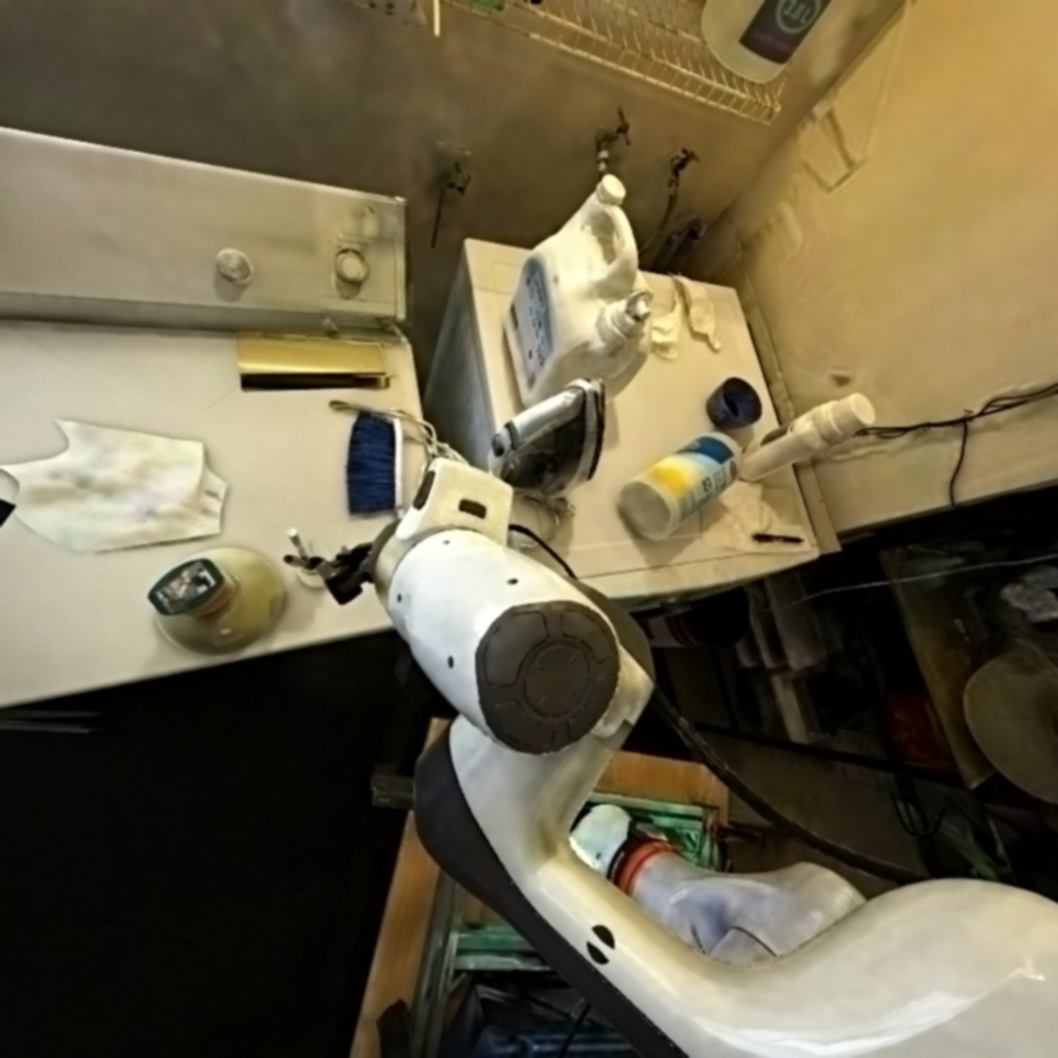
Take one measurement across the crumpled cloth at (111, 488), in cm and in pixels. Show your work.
Real size ≈ 16.0 cm
Endpoints: (102, 549), (121, 429)
Apparent size = √((121 − 102)² + (549 − 429)²) = 121 px
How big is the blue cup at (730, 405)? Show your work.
Real size ≈ 11.5 cm
Endpoints: (708, 417), (757, 392)
Apparent size = √((757 − 708)² + (417 − 392)²) = 55 px
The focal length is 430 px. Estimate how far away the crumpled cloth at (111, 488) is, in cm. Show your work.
Depth = focal length × real size ÷ apparent size = 430 × 16.0 ÷ 121 = 56.9 cm
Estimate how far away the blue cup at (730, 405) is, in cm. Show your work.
Depth = focal length × real size ÷ apparent size = 430 × 11.5 ÷ 55 = 89.9 cm
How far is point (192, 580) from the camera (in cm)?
46.0
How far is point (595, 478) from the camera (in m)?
0.754
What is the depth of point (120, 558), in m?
0.547
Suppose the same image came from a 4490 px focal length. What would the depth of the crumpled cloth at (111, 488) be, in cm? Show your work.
Depth = focal length × real size ÷ apparent size = 4490 × 16.0 ÷ 121 = 593.7 cm
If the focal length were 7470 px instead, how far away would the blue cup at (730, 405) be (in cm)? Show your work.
Depth = focal length × real size ÷ apparent size = 7470 × 11.5 ÷ 55 = 1561.9 cm
